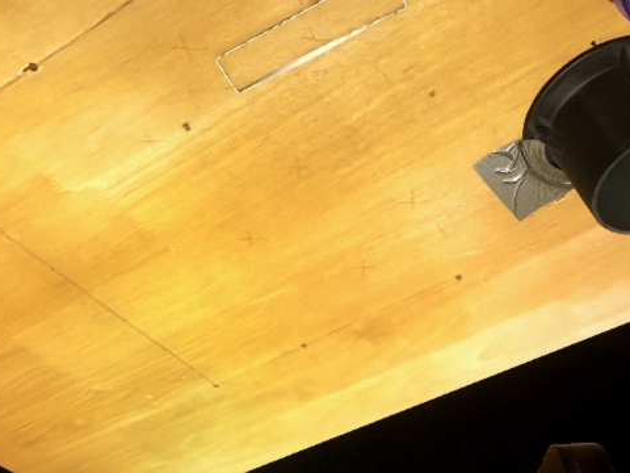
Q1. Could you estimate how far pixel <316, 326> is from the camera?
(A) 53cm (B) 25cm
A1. A

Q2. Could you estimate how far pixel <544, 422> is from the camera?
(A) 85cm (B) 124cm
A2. A

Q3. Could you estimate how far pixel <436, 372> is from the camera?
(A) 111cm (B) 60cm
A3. B

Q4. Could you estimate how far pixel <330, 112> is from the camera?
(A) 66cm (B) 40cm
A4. B

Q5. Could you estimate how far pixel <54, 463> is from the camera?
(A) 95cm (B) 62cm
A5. B

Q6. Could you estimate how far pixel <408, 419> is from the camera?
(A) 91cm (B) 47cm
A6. A

